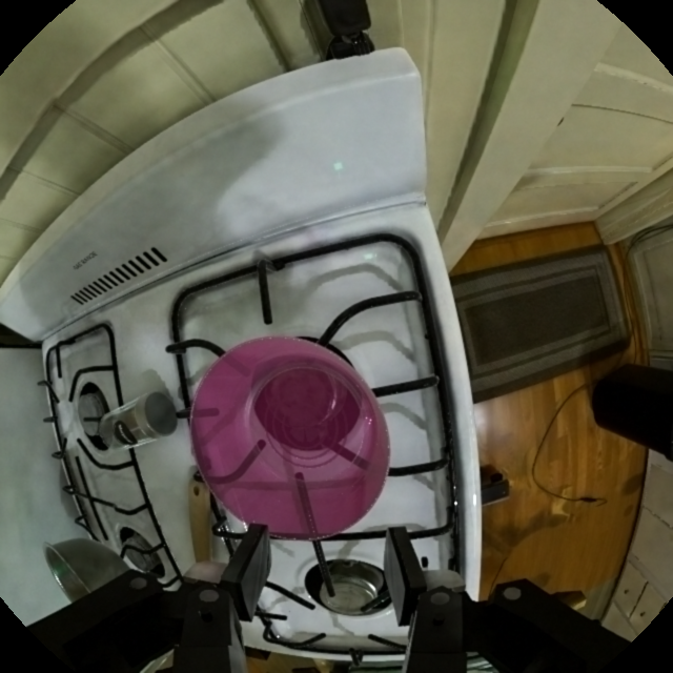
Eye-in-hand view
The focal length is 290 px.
Operator: Tell me the distance between the camera and the burner grate at x=151, y=513. A rough figure will do.
Robot: 0.26 m
Operator: Could you check which is nearer to the camera, the point at x=320, y=174 or the spice shaker at x=118, y=436?
Robot: The point at x=320, y=174
Operator: Which one is farther, camera-wise: the point at x=89, y=347 or the pink bowl at x=252, y=380?
Robot: The point at x=89, y=347
Operator: Distance between the pink bowl at x=252, y=380 and the burner grate at x=151, y=513 please
A rough figure will do.
Robot: 0.25 m
Operator: Compared with the point at x=182, y=73, is the point at x=626, y=307 farther from the camera? Write 1 for yes and 0 for no.
Robot: 1
Operator: I'm trying to tell which is farther from the camera, the point at x=586, y=455 or the point at x=186, y=227.
Robot: The point at x=586, y=455
